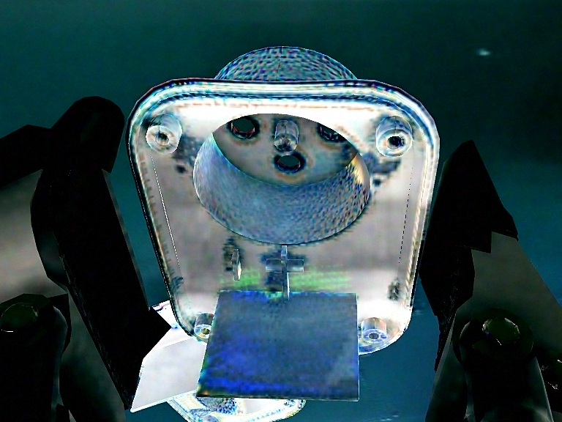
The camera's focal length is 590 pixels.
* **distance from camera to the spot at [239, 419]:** 257 millimeters
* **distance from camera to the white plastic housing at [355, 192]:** 123 millimeters
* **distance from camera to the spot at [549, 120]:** 177 millimeters
